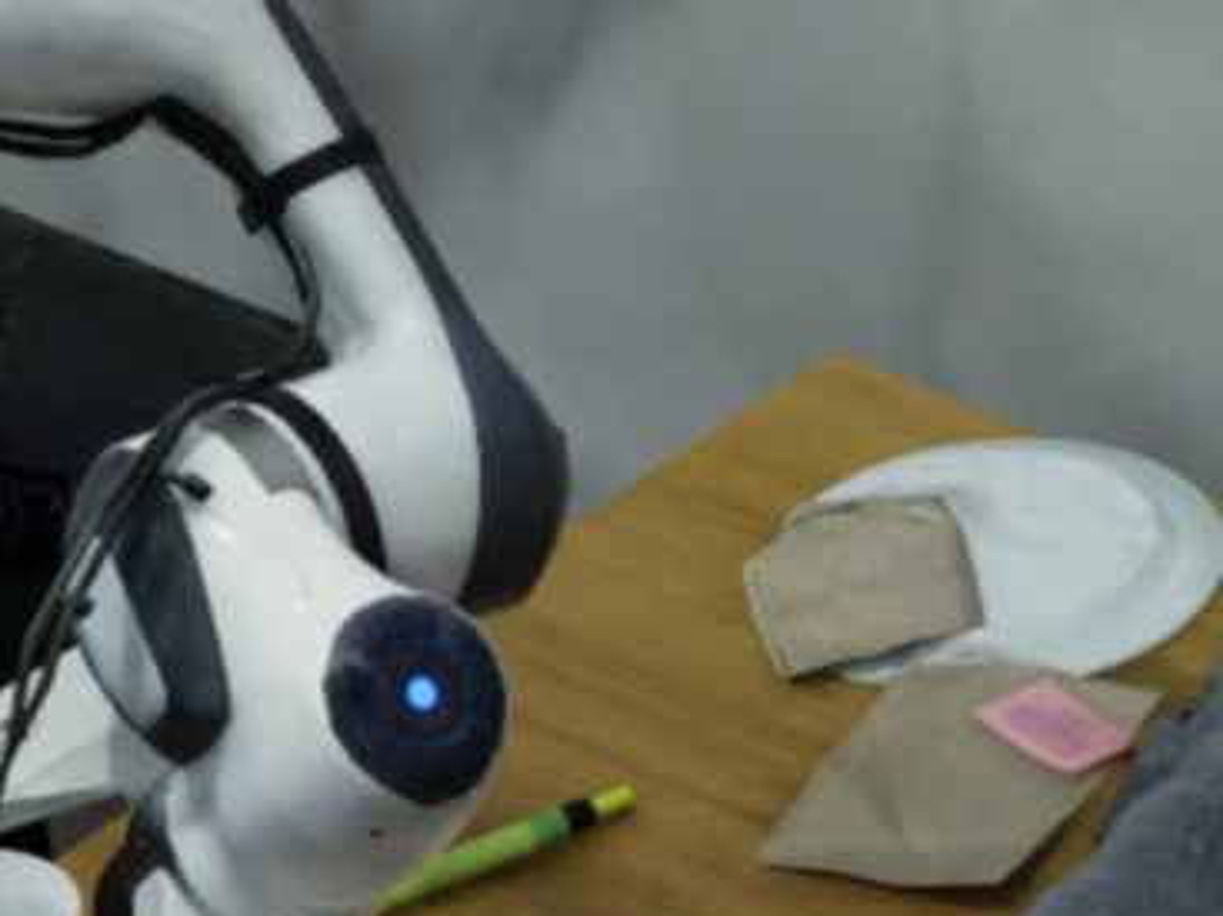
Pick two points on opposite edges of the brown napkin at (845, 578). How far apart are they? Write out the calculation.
True span ≈ 9.1 cm
Edge pixels: (750, 602), (969, 549)
Apparent span = √((969 − 750)² + (602 − 549)²) = 225 px
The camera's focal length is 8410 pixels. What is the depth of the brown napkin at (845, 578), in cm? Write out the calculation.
Depth = focal length × true span / apparent span = 8410 × 9.1 / 225 = 340.1 cm
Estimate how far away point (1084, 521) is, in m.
3.427
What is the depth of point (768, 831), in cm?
329.8
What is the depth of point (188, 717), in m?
2.857
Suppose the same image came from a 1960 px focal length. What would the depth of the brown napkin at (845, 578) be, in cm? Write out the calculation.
Depth = focal length × true span / apparent span = 1960 × 9.1 / 225 = 79.3 cm
